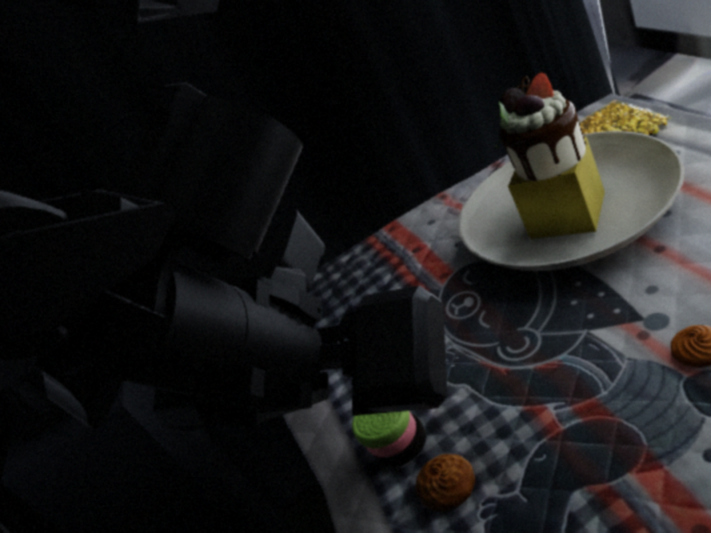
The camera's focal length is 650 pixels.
depth at the chocolate drip cake at [547, 125]: 50.6 cm
farther from camera (the dark chocolate cookie at [415, 447] vs the yellow cube at [576, 196]): the yellow cube
closer: the point at [400, 268] or the orange cookie at [710, 340]: the orange cookie at [710, 340]
farther from lens, the point at [252, 281] or the white plate at [636, 175]: the white plate at [636, 175]
